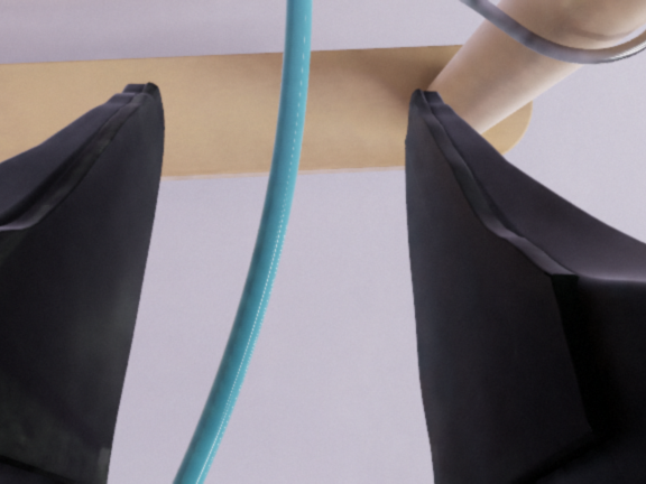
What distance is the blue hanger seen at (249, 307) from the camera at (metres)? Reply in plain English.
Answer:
About 0.165 metres from the camera.
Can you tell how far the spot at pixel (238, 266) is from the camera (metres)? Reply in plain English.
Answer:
Estimated at 0.466 metres.
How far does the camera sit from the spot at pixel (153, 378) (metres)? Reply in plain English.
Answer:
About 0.501 metres from the camera.
